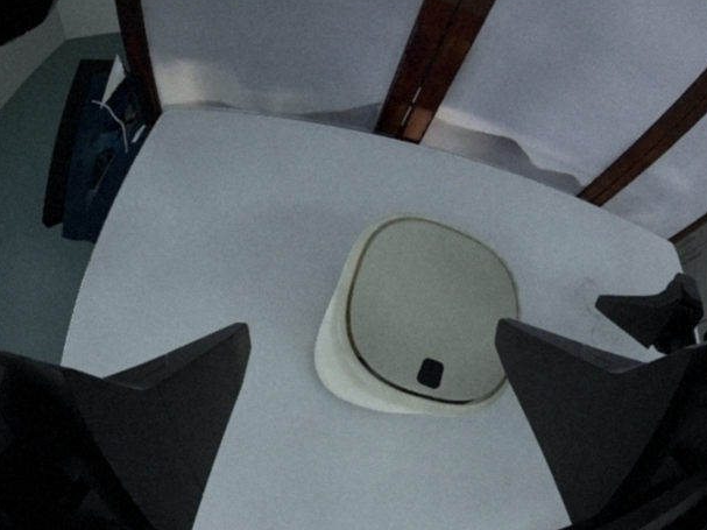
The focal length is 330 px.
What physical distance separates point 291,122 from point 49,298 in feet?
3.914

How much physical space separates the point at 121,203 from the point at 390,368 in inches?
13.76

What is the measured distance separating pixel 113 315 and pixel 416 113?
519mm

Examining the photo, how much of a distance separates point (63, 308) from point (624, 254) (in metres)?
1.645

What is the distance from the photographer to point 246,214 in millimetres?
345

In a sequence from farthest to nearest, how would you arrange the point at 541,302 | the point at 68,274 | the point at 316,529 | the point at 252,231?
the point at 68,274 > the point at 541,302 > the point at 252,231 > the point at 316,529

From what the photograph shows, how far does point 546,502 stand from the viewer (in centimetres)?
27.2

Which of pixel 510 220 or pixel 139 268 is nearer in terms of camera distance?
pixel 139 268

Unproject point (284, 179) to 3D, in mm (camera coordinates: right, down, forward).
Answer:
(-81, -101, 376)

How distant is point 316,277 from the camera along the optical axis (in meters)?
0.333

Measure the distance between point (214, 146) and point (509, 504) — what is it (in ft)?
1.816

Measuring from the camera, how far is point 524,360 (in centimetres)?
8.8

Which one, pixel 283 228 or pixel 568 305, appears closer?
pixel 283 228

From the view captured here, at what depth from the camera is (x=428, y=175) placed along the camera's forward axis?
0.433 m

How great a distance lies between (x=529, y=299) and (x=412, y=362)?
0.283 meters

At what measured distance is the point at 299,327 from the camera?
30.7 centimetres

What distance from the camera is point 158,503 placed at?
4.8cm

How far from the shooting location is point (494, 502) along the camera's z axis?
266 millimetres

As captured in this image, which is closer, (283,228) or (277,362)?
(277,362)

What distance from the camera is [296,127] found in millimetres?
418

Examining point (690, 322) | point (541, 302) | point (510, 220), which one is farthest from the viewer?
point (510, 220)

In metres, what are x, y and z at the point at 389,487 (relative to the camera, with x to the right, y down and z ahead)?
(0.034, 0.208, 0.258)

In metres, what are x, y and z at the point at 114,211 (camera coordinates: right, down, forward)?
(-0.277, -0.063, 0.309)
